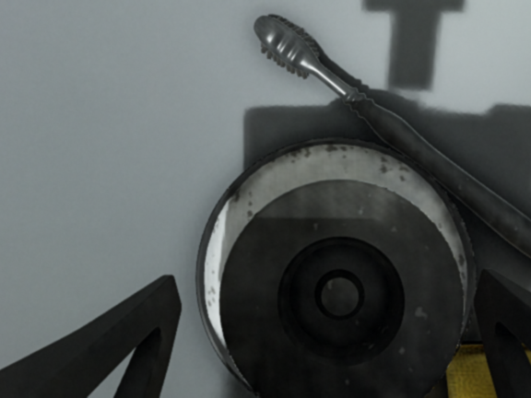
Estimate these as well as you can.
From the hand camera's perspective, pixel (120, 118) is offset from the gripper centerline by two centimetres up.
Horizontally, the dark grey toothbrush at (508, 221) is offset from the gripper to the right.
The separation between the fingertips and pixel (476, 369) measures ten centimetres.
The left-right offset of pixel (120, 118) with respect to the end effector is ten centimetres to the left.
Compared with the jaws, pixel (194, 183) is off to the left.
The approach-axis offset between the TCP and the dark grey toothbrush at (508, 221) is six centimetres.
